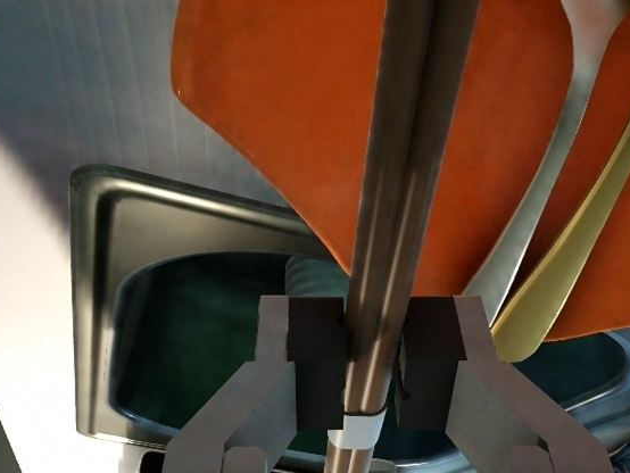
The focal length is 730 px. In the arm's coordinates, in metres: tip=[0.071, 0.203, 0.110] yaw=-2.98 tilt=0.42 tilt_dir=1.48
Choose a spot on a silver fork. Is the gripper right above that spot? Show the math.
Silver fork: at (514, 243)
Going straight down, the gripper lands at: (392, 9)
Error right in the picture ~ 0.038 m
Error up in the picture ~ -0.042 m
Picture right, in the arm's axes = (cos(yaw), sin(yaw)) = (cos(-2.98), sin(-2.98)) = (-0.987, -0.161)
Picture up, in the arm's axes = (-sin(yaw), cos(yaw)) = (0.161, -0.987)
Move = error right * picture right + error up * picture up = 0.038 * (-0.987, -0.161) + (-0.042) * (0.161, -0.987) = (-0.044, 0.035) m
Target = tip + move = (0.071, 0.203) + (-0.044, 0.035) = (0.027, 0.238) m
Distance to move = sqrt((-0.044)**2 + 0.035**2) = 0.056 m
Lined up (within 0.02 m)? 0.056 >= 0.02, so no
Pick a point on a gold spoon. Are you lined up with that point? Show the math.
Gold spoon: at (544, 282)
Going straight down, the gripper lands at: (392, 9)
Error right in the picture ~ 0.048 m
Error up in the picture ~ -0.053 m
Picture right, in the arm's axes = (cos(yaw), sin(yaw)) = (cos(-2.98), sin(-2.98)) = (-0.987, -0.161)
Picture up, in the arm's axes = (-sin(yaw), cos(yaw)) = (0.161, -0.987)
Move = error right * picture right + error up * picture up = 0.048 * (-0.987, -0.161) + (-0.053) * (0.161, -0.987) = (-0.056, 0.045) m
Target = tip + move = (0.071, 0.203) + (-0.056, 0.045) = (0.015, 0.248) m
Distance to move = sqrt((-0.056)**2 + 0.045**2) = 0.072 m
Lined up (within 0.02 m)? 0.072 >= 0.02, so no
